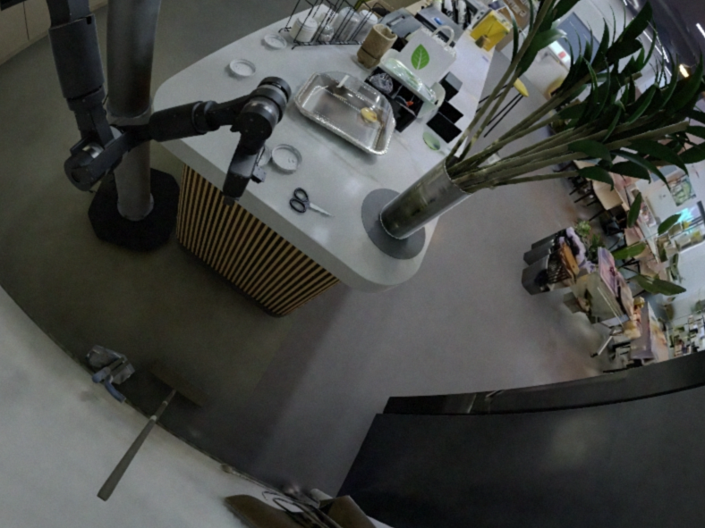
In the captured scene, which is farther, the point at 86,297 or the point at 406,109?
the point at 86,297

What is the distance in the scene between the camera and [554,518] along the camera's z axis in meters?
0.705

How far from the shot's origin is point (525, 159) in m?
0.617

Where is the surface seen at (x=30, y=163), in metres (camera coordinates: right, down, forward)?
(-1.908, -0.601, 1.338)

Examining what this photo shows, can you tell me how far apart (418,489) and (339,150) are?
1398 millimetres

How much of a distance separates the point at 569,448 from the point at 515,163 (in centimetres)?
90.0

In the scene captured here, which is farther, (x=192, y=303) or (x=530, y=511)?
(x=192, y=303)

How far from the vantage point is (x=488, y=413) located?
1.259 m

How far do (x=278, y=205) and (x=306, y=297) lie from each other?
671mm

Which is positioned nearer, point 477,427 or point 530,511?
point 530,511

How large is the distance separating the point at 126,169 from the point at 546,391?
1897 mm

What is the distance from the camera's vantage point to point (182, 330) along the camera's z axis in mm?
1581

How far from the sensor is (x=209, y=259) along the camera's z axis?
1.617 metres

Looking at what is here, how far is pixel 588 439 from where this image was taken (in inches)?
31.73

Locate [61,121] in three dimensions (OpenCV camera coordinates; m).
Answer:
(-1.856, -0.917, 1.498)

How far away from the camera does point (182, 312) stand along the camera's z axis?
1.610 metres

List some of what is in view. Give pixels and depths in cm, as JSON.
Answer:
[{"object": "green plant", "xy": [665, 155], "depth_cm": 35.3}, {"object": "tall glass vase", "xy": [410, 204], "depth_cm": 93.1}, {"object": "white paper carrier bag", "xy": [427, 64], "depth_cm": 129.9}]

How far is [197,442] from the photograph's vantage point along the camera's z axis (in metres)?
1.418
